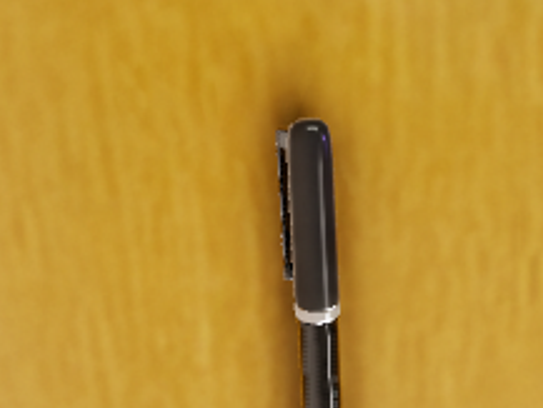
Say how far the point at (484, 249) is from the point at (86, 116).
Options: 22.9 cm | 10.8 cm | 48.4 cm
Answer: 10.8 cm
How far is the point at (86, 116) from me, looking through this camera?
Options: 103.3 cm | 60.2 cm | 35.0 cm | 20.4 cm
Answer: 20.4 cm
Let me know the depth of the point at (281, 319).
Options: 22.6 cm | 14.8 cm | 34.3 cm
Answer: 22.6 cm
hey which is further back, the point at (98, 326) or the point at (314, 131)
Options: the point at (98, 326) | the point at (314, 131)
Answer: the point at (98, 326)
dist the point at (301, 259) to the point at (281, 319)?
Options: 2.6 cm | 1.5 cm
Answer: 2.6 cm
Give me the depth of the point at (484, 249).
Options: 13.8 cm | 22.0 cm
Answer: 22.0 cm
Measure the point at (314, 131) to the point at (168, 146), straight line.
Options: 5.6 cm | 8.3 cm | 3.8 cm | 2.5 cm
Answer: 3.8 cm
Quick sanity check: the point at (168, 146) more than 10 cm out from the camera?
Options: No | Yes
Answer: Yes
